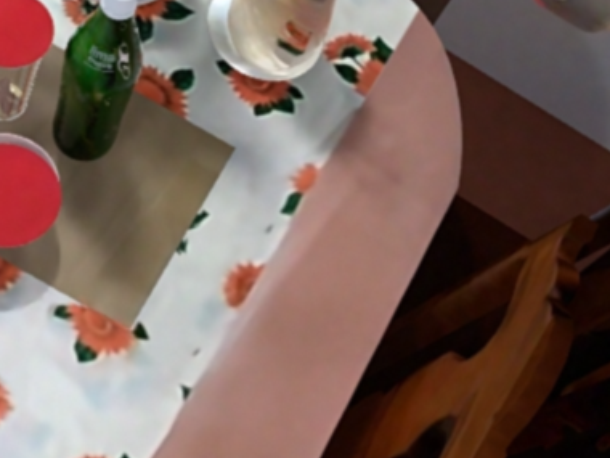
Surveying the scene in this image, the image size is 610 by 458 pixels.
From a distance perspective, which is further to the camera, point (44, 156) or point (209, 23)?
point (209, 23)

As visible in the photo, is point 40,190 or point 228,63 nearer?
point 40,190

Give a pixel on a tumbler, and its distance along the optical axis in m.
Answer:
(5, 87), 1.398 m

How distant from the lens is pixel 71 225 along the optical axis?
145.3cm

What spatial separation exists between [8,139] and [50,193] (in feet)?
0.280

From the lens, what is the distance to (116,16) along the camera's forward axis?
1237 millimetres

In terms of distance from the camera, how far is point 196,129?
1553mm

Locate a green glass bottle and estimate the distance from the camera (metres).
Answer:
(101, 76), 1.305 metres

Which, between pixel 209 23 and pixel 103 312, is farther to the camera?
pixel 209 23

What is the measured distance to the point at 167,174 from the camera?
151.6 cm

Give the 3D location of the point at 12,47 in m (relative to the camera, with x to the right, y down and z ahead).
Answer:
(-0.327, -0.202, 1.361)

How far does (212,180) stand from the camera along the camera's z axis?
153.0 cm

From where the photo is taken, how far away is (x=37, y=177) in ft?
4.524

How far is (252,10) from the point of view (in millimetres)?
1514

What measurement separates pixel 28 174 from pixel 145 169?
0.576 ft

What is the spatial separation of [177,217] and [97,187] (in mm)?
104

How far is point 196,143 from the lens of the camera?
1.544m

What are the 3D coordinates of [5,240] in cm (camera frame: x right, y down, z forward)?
(-32.7, 1.2, 133.9)

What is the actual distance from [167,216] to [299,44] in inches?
10.76
